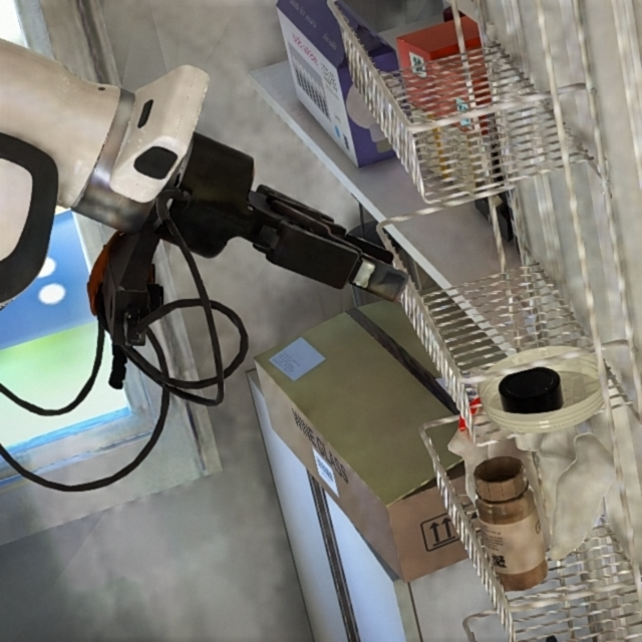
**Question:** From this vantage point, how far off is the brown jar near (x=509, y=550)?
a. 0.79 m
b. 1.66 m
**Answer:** b

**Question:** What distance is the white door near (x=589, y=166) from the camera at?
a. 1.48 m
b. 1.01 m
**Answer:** a

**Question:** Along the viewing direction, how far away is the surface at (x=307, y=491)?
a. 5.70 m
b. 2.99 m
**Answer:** b

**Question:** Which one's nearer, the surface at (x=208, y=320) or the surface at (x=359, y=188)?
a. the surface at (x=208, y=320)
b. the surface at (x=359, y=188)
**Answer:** a

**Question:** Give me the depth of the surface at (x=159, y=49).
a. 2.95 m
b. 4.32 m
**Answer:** a

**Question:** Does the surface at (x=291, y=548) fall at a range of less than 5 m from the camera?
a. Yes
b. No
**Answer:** a

